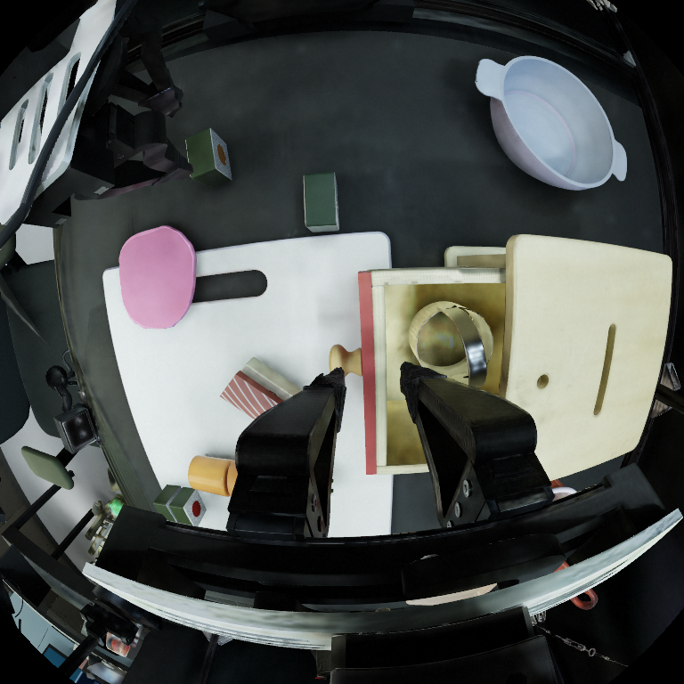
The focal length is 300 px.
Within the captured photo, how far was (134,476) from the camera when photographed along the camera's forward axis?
0.30 metres

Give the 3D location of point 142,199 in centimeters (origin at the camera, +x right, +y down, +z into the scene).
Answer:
(-18.5, -13.3, 21.3)

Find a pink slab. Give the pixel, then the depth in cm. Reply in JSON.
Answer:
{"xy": [156, 294], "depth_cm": 22.4}

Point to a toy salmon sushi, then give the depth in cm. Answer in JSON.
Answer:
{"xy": [248, 389], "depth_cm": 21.5}

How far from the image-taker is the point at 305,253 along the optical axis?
0.22m

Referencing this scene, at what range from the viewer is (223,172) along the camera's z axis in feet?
0.62

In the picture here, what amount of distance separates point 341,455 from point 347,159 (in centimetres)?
25.7

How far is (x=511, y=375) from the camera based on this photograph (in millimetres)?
130

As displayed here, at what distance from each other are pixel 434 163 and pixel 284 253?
5.58 inches

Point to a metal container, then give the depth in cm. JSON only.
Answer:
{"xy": [475, 365], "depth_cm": 15.7}

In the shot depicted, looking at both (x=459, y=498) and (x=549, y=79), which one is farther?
(x=549, y=79)

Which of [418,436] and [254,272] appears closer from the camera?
[418,436]

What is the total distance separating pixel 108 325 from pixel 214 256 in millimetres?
151

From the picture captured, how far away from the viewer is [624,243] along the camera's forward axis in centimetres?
20.7

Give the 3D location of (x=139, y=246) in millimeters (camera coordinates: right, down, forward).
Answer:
(-179, -85, 212)

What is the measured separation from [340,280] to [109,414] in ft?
1.01

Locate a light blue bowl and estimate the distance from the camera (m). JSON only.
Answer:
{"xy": [559, 136], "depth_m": 0.183}

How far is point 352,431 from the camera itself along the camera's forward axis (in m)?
0.26

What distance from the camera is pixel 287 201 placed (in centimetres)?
21.5

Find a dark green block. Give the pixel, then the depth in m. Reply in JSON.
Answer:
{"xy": [326, 188], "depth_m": 0.178}

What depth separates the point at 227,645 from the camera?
405 millimetres
